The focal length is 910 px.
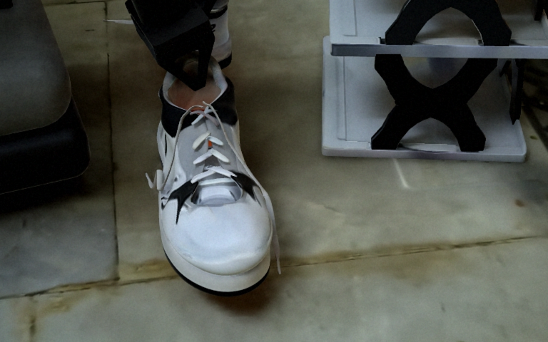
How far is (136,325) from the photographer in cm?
91.2

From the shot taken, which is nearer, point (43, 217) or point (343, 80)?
point (43, 217)

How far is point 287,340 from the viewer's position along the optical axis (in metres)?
0.900

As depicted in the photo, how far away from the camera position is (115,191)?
1070 millimetres

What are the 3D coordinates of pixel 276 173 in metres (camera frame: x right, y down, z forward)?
(0.003, 0.003, 1.098)

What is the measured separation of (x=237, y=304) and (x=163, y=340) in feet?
0.282

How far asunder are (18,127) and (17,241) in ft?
0.431

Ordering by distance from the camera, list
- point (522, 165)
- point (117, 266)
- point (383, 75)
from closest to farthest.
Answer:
point (117, 266)
point (383, 75)
point (522, 165)

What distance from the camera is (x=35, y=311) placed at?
36.46 inches

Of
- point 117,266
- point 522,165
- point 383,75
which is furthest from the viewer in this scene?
point 522,165

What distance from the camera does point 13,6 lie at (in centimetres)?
102.3

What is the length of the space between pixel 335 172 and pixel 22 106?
377 millimetres

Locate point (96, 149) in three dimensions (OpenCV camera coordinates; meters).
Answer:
(-0.220, -0.026, 1.130)

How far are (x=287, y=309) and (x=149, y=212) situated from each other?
0.701ft

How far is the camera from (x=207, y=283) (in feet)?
2.846

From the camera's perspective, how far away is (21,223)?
3.366 ft

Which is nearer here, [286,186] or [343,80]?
[286,186]

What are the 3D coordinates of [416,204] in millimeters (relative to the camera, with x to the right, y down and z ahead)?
(165, 39, 1057)

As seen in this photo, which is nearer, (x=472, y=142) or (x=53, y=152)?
(x=53, y=152)

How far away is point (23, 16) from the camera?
1007 millimetres

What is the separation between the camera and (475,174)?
1.100 meters

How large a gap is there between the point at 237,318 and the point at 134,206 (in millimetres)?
208
